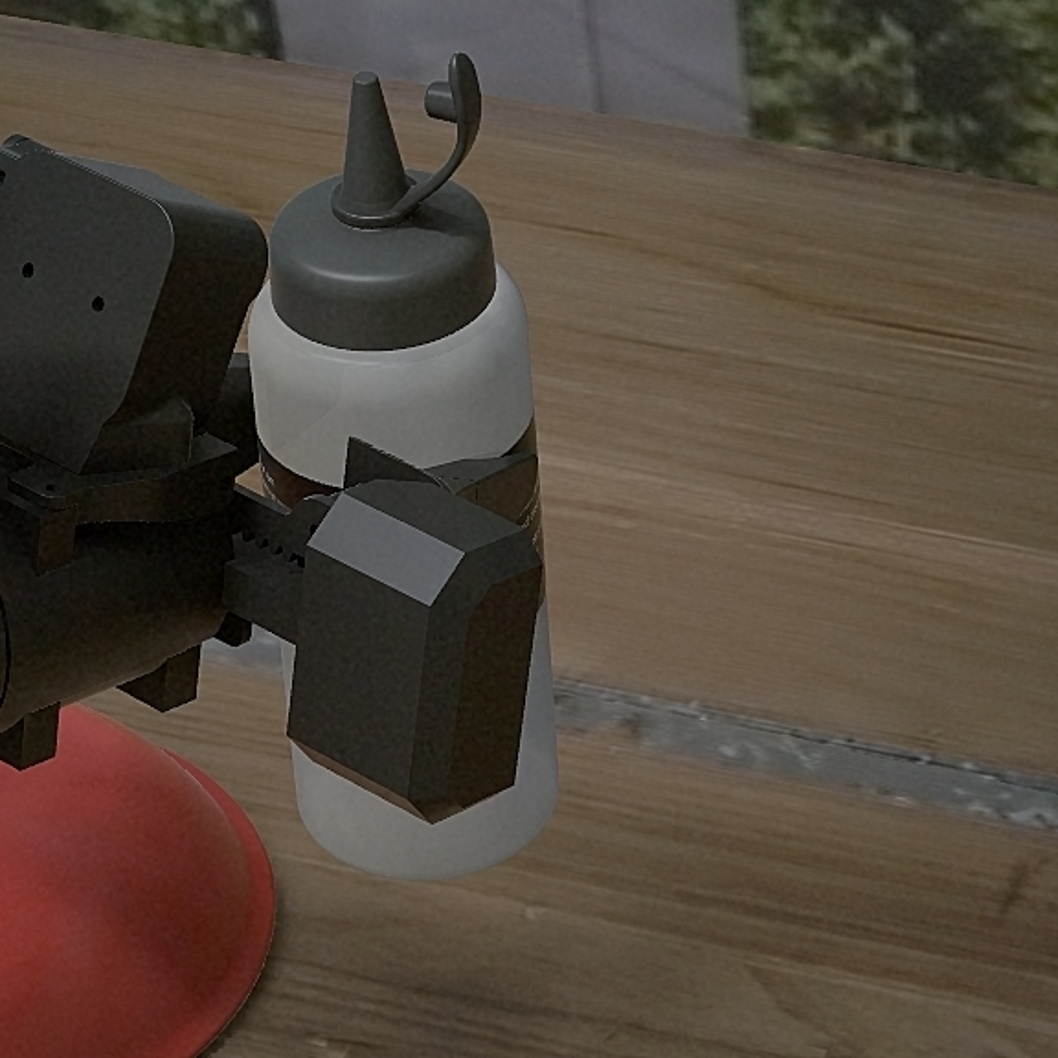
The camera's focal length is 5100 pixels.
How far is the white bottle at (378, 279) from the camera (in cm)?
114.5
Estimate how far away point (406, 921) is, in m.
1.26
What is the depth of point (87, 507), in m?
1.01
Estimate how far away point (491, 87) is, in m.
1.57
